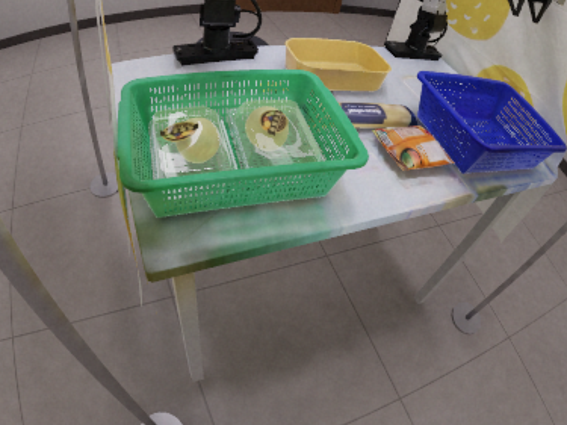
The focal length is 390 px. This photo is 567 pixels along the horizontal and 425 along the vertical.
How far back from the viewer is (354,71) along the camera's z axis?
0.81 meters

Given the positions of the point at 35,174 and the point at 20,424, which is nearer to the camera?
the point at 20,424

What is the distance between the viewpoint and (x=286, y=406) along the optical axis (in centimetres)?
108.3

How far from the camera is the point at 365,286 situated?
1415 millimetres

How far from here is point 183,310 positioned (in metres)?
0.70

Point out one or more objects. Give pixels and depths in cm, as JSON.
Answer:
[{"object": "green basket", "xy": [130, 108], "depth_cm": 55.2}, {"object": "clear plastic container", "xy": [288, 148], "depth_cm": 58.0}, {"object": "blue basket", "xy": [461, 109], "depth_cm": 88.8}, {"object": "orange food packet", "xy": [408, 145], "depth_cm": 71.2}, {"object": "yellow tray", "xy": [354, 71], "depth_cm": 81.4}]

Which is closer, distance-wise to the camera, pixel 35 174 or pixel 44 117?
pixel 35 174

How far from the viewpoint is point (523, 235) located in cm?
177.6

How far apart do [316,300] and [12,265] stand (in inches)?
46.80

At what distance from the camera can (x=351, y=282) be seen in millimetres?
1418

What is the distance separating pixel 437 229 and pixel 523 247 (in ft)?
1.75

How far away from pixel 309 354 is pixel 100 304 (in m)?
0.73

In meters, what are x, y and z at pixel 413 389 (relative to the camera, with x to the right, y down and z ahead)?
(0.448, 0.594, 1.173)

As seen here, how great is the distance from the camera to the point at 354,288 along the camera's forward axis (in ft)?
4.60

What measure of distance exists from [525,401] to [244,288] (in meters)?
1.19

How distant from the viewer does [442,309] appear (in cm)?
140.2

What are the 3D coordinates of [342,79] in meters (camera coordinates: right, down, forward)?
(0.130, -0.299, 0.827)

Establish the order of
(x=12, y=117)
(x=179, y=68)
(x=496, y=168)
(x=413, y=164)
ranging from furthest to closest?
(x=12, y=117)
(x=179, y=68)
(x=496, y=168)
(x=413, y=164)
